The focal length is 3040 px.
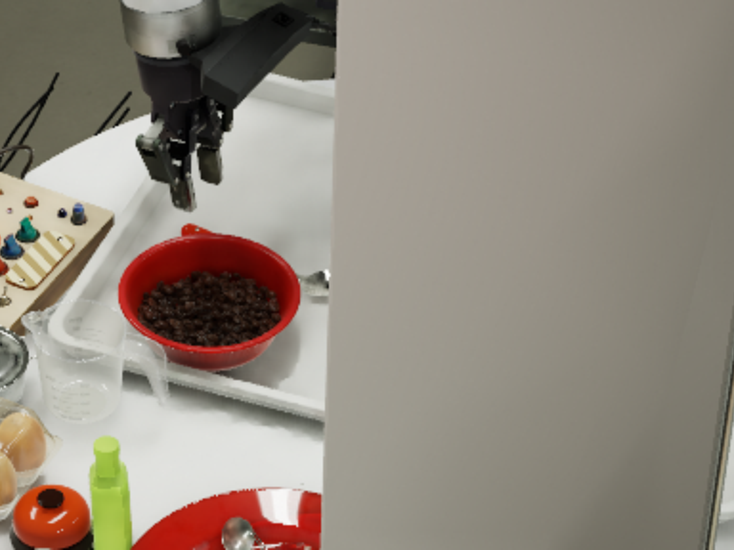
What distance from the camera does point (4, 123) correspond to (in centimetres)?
421.6

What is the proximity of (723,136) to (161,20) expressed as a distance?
1563mm

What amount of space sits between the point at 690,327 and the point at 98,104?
10.179 ft

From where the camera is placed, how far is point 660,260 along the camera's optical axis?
1190 millimetres

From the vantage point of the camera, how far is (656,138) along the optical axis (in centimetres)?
115.4

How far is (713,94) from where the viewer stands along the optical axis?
3.717 feet

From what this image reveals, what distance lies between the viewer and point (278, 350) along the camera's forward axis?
274.5 centimetres

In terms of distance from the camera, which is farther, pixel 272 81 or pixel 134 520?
pixel 272 81

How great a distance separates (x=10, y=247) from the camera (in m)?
2.79

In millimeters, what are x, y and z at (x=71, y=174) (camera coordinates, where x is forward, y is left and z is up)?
(2942, 286, 97)

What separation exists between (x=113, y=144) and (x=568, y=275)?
180.5cm

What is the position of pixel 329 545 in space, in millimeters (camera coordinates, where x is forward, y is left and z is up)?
(1354, 17, -120)

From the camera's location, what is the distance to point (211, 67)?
2660mm

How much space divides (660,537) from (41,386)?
148.3 cm

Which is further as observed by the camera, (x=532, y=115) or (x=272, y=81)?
(x=272, y=81)

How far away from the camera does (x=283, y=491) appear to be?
8.459 ft

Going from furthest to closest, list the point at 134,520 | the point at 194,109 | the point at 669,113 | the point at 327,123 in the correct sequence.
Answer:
1. the point at 327,123
2. the point at 194,109
3. the point at 134,520
4. the point at 669,113
